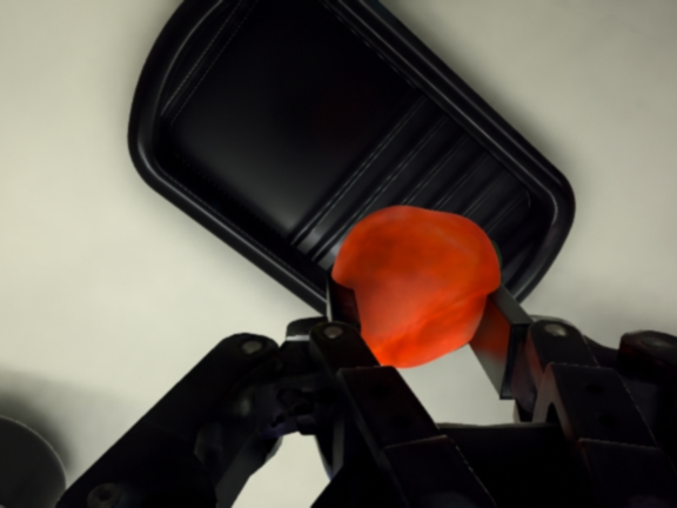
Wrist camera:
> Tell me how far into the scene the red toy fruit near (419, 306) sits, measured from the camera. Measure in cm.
14.7 centimeters
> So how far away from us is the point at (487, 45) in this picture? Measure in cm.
31.3 centimeters
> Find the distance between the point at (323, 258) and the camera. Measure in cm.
35.4 centimeters
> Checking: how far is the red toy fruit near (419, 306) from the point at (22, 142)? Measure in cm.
28.5 centimeters
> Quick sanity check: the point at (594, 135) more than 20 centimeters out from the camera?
yes
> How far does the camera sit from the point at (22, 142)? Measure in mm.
317 millimeters
